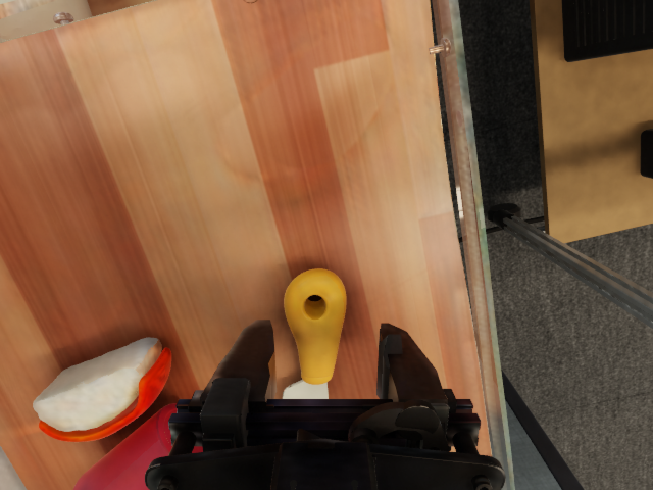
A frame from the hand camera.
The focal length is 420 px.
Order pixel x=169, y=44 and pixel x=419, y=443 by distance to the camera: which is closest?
pixel x=419, y=443
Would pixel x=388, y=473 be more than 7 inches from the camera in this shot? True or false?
false
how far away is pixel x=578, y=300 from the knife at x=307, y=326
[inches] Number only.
31
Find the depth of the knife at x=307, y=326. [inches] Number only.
7
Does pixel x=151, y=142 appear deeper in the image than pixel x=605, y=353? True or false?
false
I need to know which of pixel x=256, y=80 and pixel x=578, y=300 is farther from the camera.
pixel x=578, y=300
